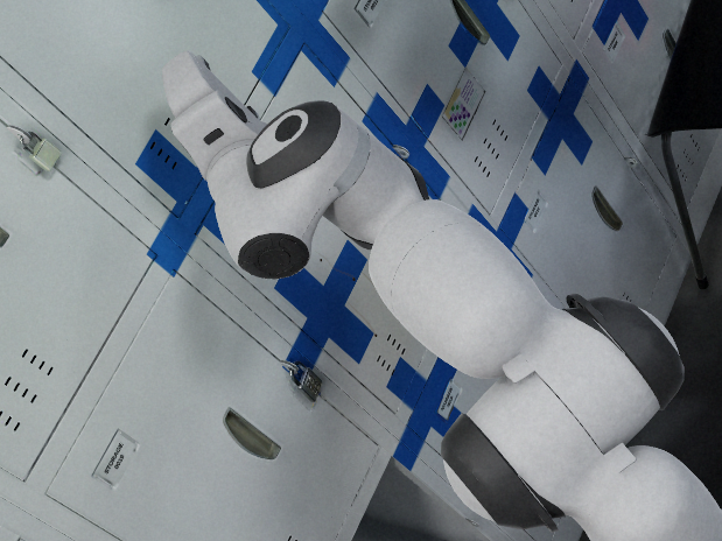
proximity winner the spot at pixel (668, 468) vs the locker door located at (581, 205)	The spot at pixel (668, 468)
the card located at (461, 120) z-depth	1.95m
viewer distance to the spot at pixel (502, 408)	1.06m
the spot at pixel (660, 30) depth beyond the spot at pixel (142, 28)	0.81m
3D distance between the spot at pixel (312, 274) and the card located at (461, 120)	0.37m
the spot at pixel (677, 400) camera distance	2.33m
